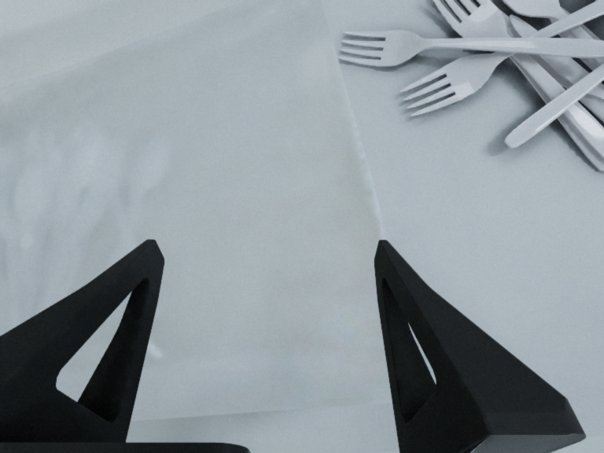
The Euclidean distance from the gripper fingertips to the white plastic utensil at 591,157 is 19.2 centimeters.
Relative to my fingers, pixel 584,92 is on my right.
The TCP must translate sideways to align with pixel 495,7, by 13.1 centimeters to the right.
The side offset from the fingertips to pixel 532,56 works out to 15.3 centimeters to the right.
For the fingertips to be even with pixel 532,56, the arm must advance 12.3 centimeters.
